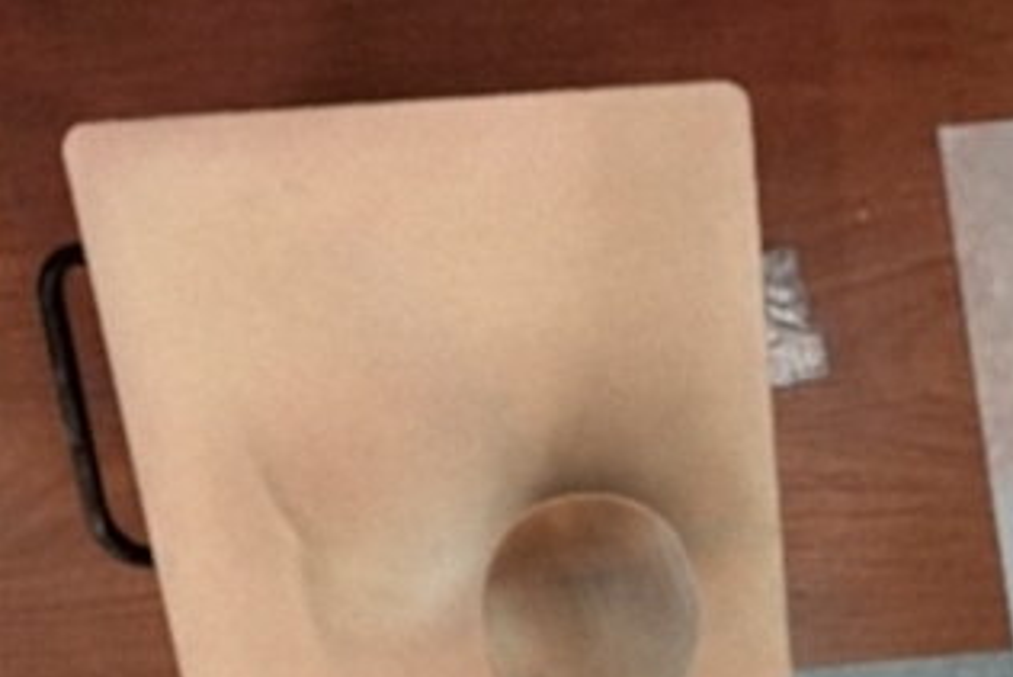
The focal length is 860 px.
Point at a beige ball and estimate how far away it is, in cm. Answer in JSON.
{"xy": [585, 575], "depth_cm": 16.9}
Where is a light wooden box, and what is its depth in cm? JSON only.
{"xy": [331, 415], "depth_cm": 20.7}
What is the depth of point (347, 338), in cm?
20.3
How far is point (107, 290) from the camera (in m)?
0.202
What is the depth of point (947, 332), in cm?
30.2
